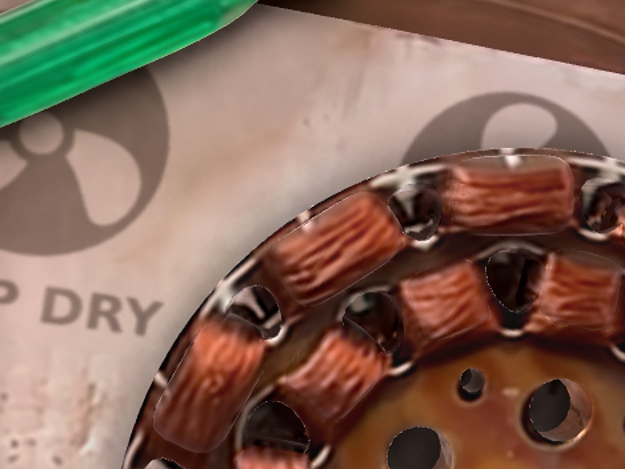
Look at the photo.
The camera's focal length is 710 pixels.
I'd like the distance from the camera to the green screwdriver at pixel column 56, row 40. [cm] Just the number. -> 11.6
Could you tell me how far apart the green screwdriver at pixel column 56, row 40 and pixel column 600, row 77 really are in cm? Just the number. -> 9.5
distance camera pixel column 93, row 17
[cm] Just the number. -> 11.7
